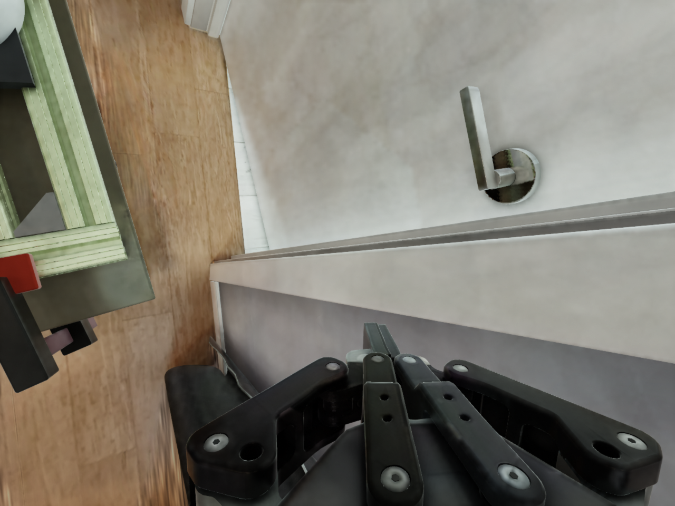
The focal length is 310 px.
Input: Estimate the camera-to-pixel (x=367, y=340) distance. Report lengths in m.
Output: From the lens, pixel (x=367, y=340) is about 0.153 meters away.
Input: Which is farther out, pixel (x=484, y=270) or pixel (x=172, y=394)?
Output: Measured from the camera, the farther of pixel (x=484, y=270) and pixel (x=172, y=394) is pixel (x=172, y=394).
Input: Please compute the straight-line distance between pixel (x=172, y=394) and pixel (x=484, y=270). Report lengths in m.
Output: Measured in 3D, the distance from pixel (x=172, y=394) to pixel (x=484, y=270) is 0.891 meters.
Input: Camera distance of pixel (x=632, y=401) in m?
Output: In this image, the depth of pixel (x=632, y=401) is roughly 0.159 meters.
